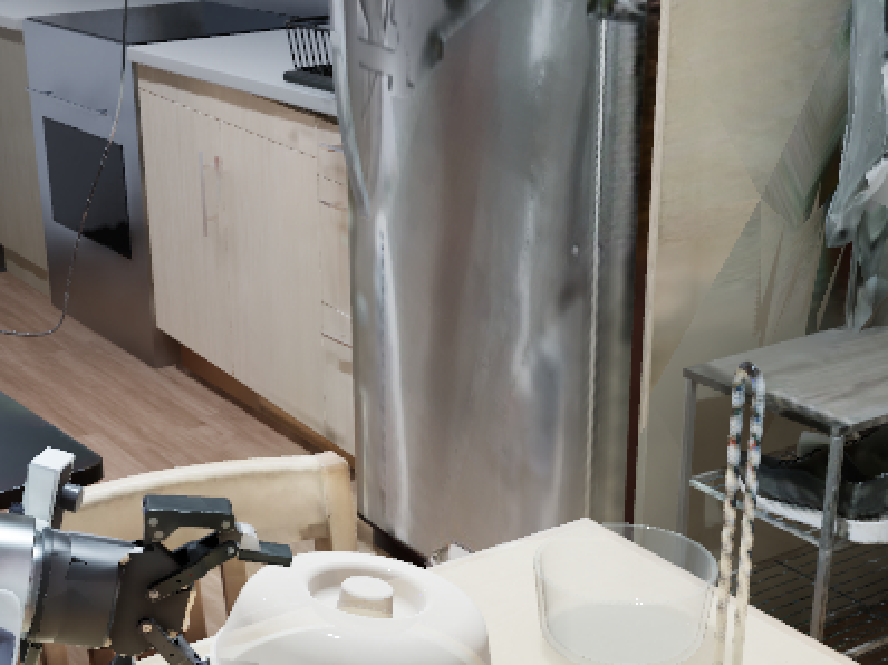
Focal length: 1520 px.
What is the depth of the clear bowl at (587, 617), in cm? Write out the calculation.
True size ~ 14.1 cm
Edge pixels: (537, 599), (711, 599)
Size in the image = 711 - 537 = 174 px
Distance = focal length * true size / size in the image = 1520 * 14.1 / 174 = 123.2 cm
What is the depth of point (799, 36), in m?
2.35
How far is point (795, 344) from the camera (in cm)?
251.8
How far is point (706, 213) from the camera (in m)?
2.37
